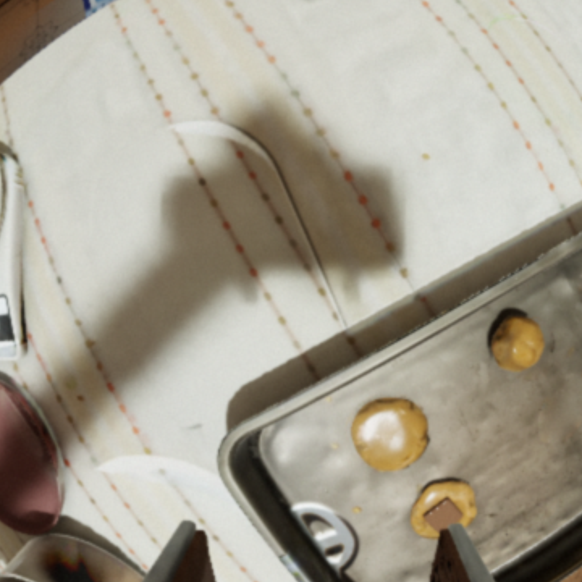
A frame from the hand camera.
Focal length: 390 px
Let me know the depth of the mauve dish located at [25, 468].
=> 31.4 cm
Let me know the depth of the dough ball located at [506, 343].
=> 24.9 cm
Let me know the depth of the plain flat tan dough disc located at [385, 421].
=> 27.5 cm
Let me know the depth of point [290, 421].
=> 29.0 cm
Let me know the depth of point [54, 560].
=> 26.1 cm
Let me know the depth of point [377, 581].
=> 28.2 cm
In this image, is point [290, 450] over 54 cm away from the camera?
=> nope
